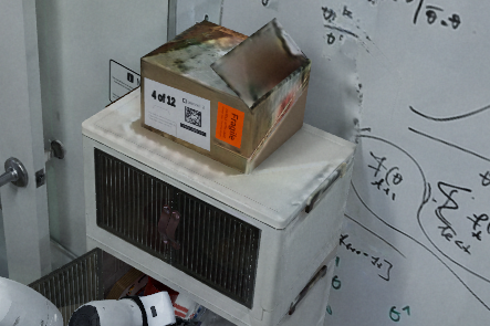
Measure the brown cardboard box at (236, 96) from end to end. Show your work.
True size ≈ 32.4 cm
Endpoints: (140, 96), (307, 96)
Size in the image = 307 - 140 = 167 px
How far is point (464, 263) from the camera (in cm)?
161.5
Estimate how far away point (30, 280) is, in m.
2.538
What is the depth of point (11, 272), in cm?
259.9
